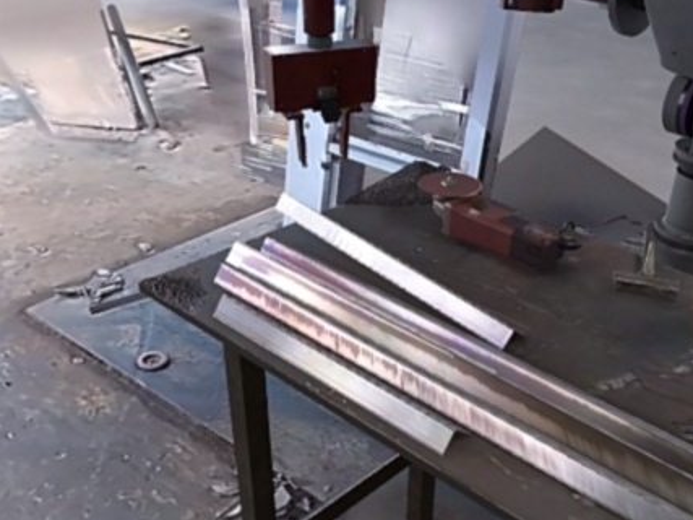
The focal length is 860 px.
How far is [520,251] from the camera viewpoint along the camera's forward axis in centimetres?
135.5

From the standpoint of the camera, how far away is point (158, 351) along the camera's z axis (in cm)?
252.9

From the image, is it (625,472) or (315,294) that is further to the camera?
(315,294)

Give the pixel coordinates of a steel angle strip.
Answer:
[580,433]

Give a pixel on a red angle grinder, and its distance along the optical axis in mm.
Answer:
[515,242], 1358 mm

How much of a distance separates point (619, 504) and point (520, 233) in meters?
0.565

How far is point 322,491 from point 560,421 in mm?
1140

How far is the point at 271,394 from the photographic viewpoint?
236.3cm

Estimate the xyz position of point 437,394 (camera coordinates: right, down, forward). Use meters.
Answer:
(0.110, 0.168, 1.041)

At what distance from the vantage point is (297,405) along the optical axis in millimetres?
2316

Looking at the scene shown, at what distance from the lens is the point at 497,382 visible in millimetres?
1041

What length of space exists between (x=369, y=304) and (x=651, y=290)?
0.429 metres

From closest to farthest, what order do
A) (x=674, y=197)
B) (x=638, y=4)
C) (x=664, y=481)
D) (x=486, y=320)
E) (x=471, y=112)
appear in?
1. (x=664, y=481)
2. (x=486, y=320)
3. (x=638, y=4)
4. (x=674, y=197)
5. (x=471, y=112)

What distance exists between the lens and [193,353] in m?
2.545

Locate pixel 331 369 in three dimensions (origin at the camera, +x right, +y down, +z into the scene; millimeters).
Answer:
(-20, 143, 1087)

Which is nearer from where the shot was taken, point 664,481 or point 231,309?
point 664,481

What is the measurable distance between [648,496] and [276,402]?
1.558 m

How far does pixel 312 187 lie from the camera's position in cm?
246.4

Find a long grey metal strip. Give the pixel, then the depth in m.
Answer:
[357, 247], 1.395 m

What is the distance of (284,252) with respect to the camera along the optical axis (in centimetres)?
137.2
